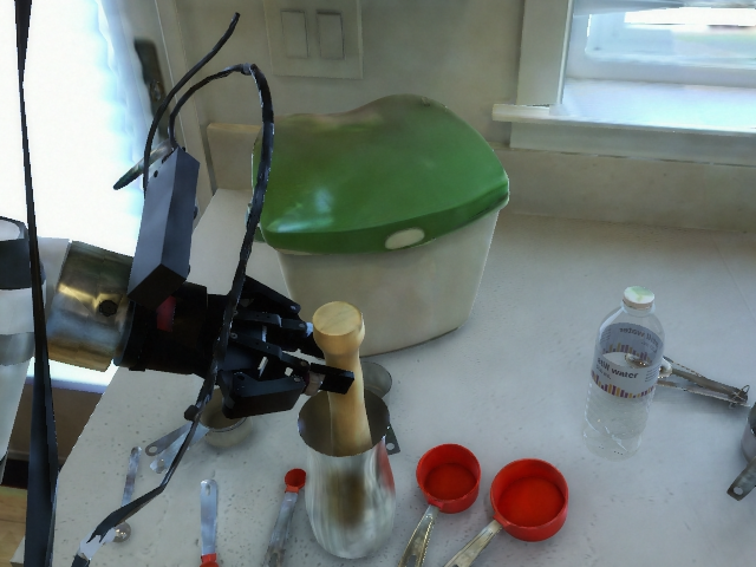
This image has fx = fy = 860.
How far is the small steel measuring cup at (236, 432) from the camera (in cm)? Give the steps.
Physical span ~ 4.9 cm
Edges: (208, 442), (252, 427)
Apparent span = sqrt((252 - 208)**2 + (442 - 427)**2) = 46 px
Distance from the camera = focal length * physical span / apparent span = 860 * 4.9 / 46 = 91.6 cm
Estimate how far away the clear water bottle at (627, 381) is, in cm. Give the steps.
Physical span ~ 6.3 cm
Edges: (589, 375), (655, 386)
Apparent span = sqrt((655 - 589)**2 + (386 - 375)**2) = 67 px
Distance from the camera = focal length * physical span / apparent span = 860 * 6.3 / 67 = 80.9 cm
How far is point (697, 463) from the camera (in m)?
0.89
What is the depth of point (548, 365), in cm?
100.0
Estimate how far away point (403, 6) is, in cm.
107.0
